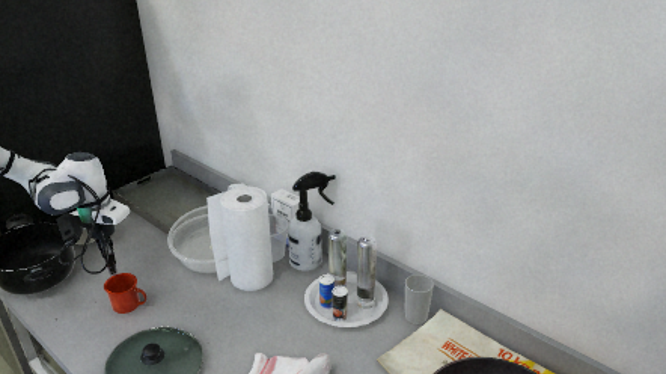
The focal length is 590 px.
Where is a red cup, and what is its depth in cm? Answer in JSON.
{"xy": [124, 282], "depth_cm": 167.8}
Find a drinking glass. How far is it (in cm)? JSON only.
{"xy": [418, 282], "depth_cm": 154.5}
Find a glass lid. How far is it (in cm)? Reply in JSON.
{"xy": [161, 359], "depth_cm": 144.4}
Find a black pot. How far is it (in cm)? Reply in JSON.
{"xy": [35, 254], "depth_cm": 189.3}
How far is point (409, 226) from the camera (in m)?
1.53
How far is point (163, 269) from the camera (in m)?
1.80
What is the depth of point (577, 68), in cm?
105.5
